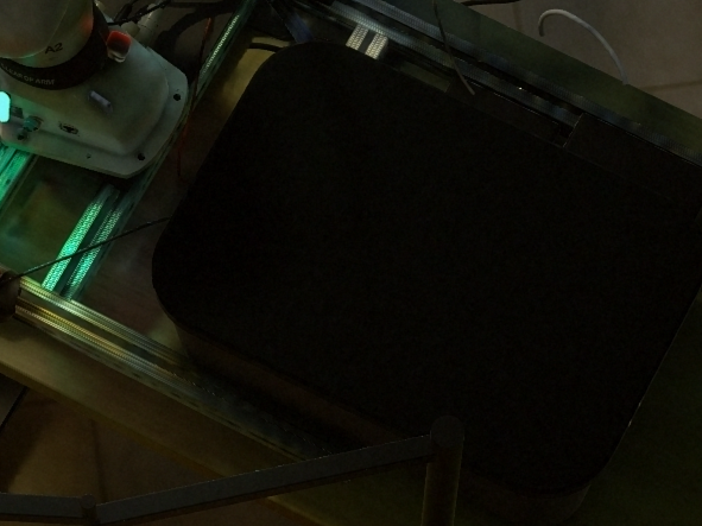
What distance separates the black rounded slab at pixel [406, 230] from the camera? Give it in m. 4.49m
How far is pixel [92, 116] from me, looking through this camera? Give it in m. 4.62m
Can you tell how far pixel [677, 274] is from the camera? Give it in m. 4.48m
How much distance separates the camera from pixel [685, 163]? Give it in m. 4.62m
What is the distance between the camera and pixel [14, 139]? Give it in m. 4.68m
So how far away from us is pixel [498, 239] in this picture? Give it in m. 4.49m
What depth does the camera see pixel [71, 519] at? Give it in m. 4.17m
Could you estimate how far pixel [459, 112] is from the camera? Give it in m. 4.54m
